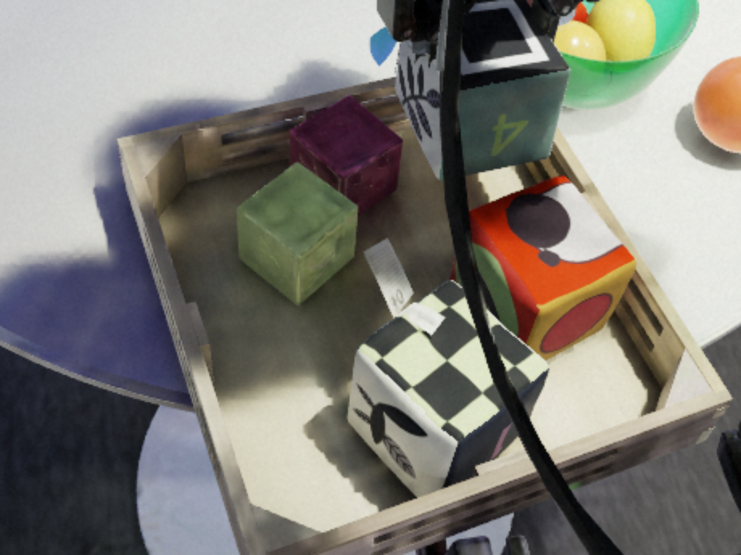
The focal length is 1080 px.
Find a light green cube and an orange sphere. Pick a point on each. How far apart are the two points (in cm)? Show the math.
Light green cube: at (310, 246), depth ≈ 64.6 cm
Orange sphere: at (740, 103), depth ≈ 76.3 cm
Difference across the image ≈ 30.6 cm
Depth difference = 76.3 − 64.6 = 11.7 cm
Distance = √(difference across the image² + depth difference²) = √(30.6² + 11.7²) = 32.8 cm
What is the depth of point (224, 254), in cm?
70.1
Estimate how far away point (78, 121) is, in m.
0.764
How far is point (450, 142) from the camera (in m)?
0.308
